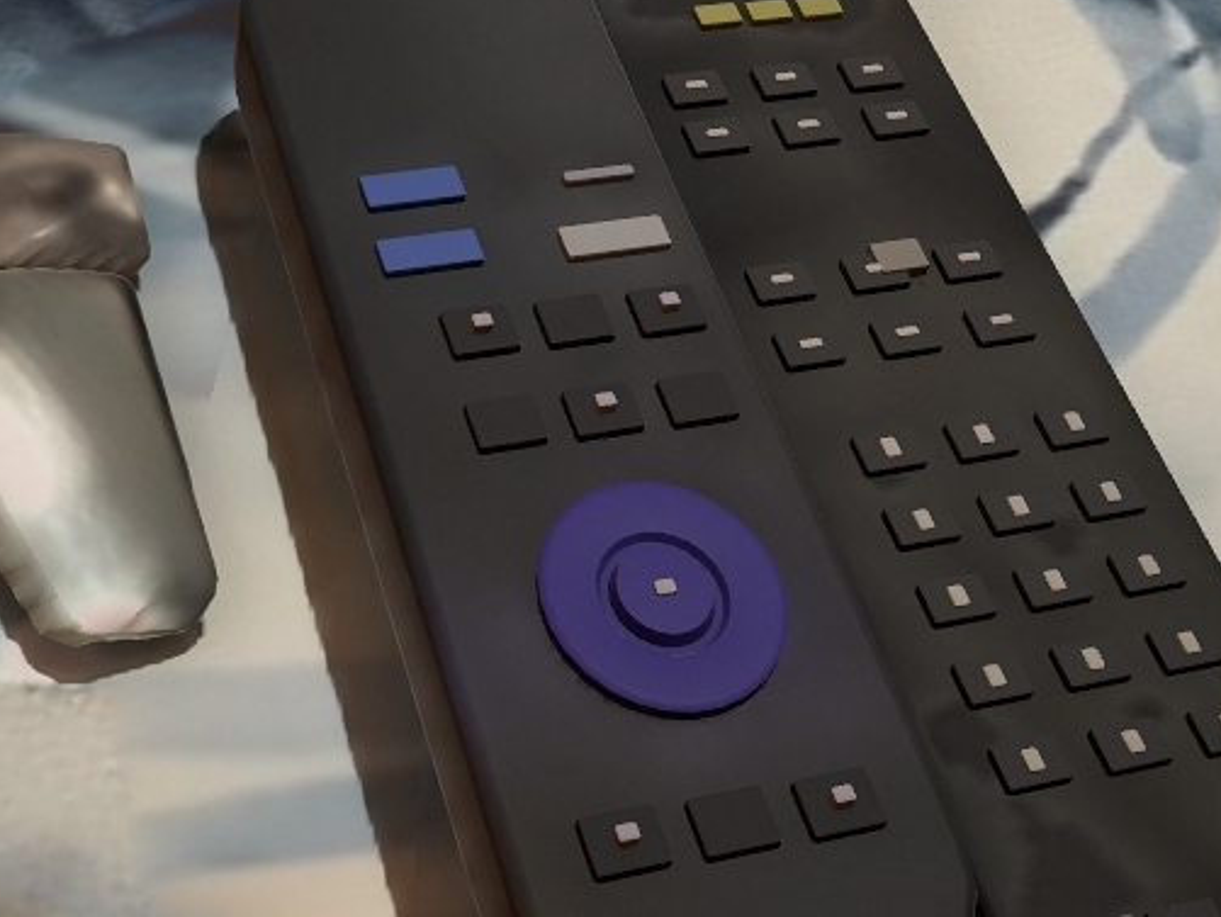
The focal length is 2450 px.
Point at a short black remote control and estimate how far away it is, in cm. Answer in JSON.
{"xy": [682, 728], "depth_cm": 21.9}
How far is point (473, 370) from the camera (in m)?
0.243
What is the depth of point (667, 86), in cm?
28.2
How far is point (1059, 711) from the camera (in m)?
0.234
